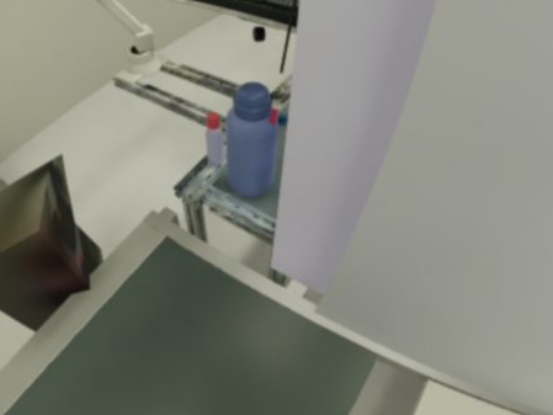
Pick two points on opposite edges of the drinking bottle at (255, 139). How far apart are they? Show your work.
True size: about 8.7 cm
Endpoints: (225, 139), (277, 139)
Size in the image = 277 - 225 = 52 px
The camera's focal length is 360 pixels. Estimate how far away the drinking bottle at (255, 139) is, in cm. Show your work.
Depth = focal length * true size / size in the image = 360 * 8.7 / 52 = 60.2 cm
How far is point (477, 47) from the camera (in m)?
0.19
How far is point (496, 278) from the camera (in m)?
0.28
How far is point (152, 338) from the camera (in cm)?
49.7
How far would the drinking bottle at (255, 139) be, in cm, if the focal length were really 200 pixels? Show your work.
Depth = focal length * true size / size in the image = 200 * 8.7 / 52 = 33.5 cm
